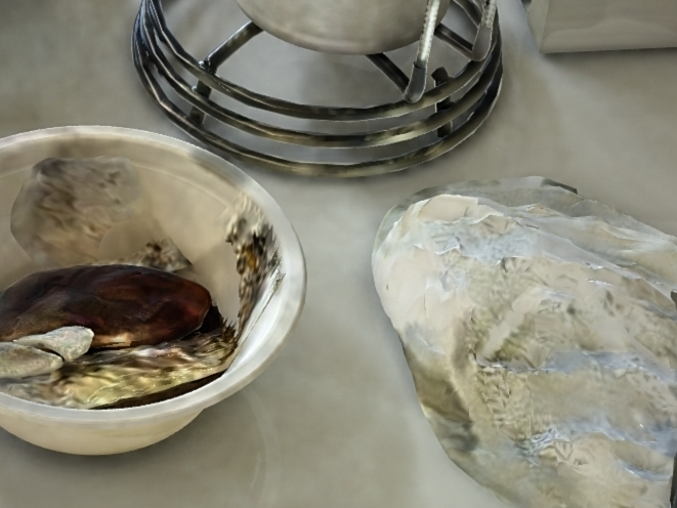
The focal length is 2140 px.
Query: Does the white bowl @ (50, 179) lie beyond 56 centimeters of the camera?
A) No
B) Yes
Result: B)
Query: How far does the camera sit from point (487, 134)?
A) 61.5 centimeters
B) 145.6 centimeters
C) 94.6 centimeters
Result: C)
Query: What's the camera's distance to point (32, 436)?
A) 77.8 centimeters
B) 128.4 centimeters
Result: A)
Query: depth from camera for point (645, 306)
A) 147.9 centimeters
B) 44.7 centimeters
C) 81.3 centimeters
Result: C)
Query: Give the 3D distance separating the white bowl @ (50, 179) and point (426, 196).
A) 9.6 centimeters
B) 29.5 centimeters
C) 5.5 centimeters
D) 16.8 centimeters
Result: D)
Query: Tell me the distance from the camera to point (42, 214).
A) 39.0 centimeters
B) 181.6 centimeters
C) 391.7 centimeters
D) 84.2 centimeters
Result: D)
Query: Let me check the distance from point (434, 238) to point (42, 214).
A) 32.3 centimeters
B) 15.5 centimeters
C) 46.8 centimeters
D) 22.4 centimeters
Result: B)
